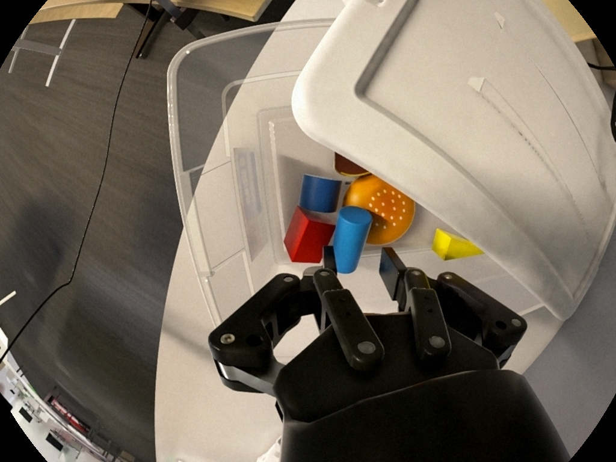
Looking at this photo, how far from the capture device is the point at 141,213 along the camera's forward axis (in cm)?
132.5

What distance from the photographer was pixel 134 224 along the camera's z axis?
4.425 ft

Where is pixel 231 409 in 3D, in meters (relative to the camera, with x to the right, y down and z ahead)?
(-0.144, 0.337, 0.348)

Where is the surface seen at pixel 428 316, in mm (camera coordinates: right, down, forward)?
(46, 33, 80)

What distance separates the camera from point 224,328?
81 mm

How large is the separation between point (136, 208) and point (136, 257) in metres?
0.369

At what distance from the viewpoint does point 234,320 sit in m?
0.085

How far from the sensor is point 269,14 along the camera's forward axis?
95.8 centimetres

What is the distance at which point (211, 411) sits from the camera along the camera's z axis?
356mm

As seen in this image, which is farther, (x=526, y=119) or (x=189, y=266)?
(x=189, y=266)

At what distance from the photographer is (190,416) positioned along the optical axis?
372 mm

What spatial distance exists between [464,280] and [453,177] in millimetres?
56

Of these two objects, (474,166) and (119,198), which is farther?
(119,198)

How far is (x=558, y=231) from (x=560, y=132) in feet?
0.239

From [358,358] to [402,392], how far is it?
0.030 m

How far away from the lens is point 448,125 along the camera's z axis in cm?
9.4

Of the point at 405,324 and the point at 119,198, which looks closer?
the point at 405,324
